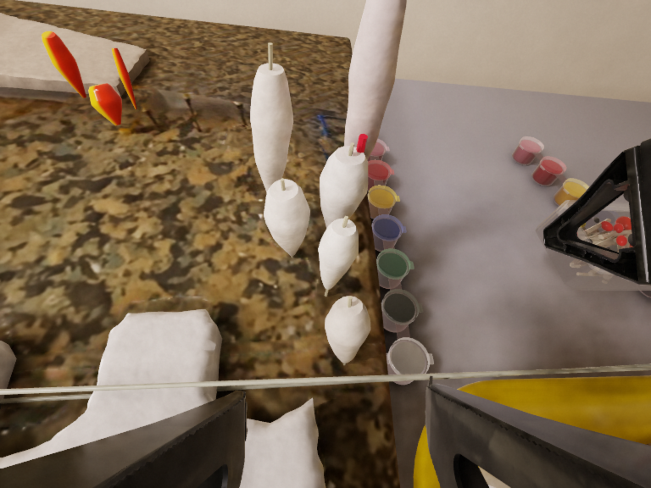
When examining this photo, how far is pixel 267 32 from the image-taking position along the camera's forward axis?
0.344 metres

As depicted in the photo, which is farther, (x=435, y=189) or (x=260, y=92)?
(x=435, y=189)

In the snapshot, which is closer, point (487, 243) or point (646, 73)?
point (487, 243)

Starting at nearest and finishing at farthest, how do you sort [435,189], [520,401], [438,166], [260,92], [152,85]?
1. [260,92]
2. [520,401]
3. [152,85]
4. [435,189]
5. [438,166]

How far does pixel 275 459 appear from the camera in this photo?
0.348ft

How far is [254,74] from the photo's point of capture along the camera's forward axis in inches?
11.43

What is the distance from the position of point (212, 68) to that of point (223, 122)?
8.2 cm

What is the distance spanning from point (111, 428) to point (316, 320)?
86 mm

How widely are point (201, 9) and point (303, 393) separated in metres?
0.495

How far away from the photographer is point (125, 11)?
42.7 cm

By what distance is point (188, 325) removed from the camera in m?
0.129

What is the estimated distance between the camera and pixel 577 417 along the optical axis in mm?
157

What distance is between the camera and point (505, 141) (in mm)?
361

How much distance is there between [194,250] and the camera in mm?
174

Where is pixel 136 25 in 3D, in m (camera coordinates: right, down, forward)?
(-0.186, -0.214, 0.321)

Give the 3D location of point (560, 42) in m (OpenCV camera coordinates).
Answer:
(0.343, -0.294, 0.478)
